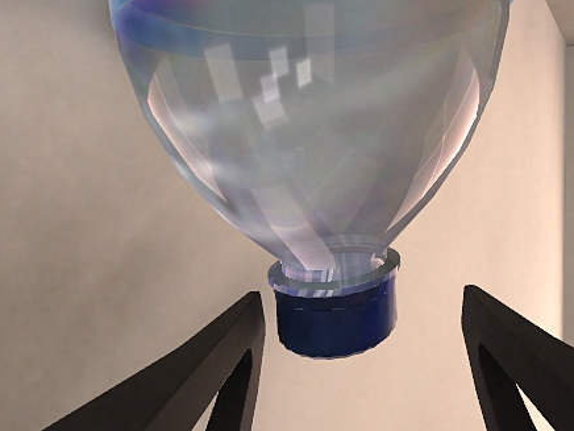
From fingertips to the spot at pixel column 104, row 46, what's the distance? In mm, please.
94
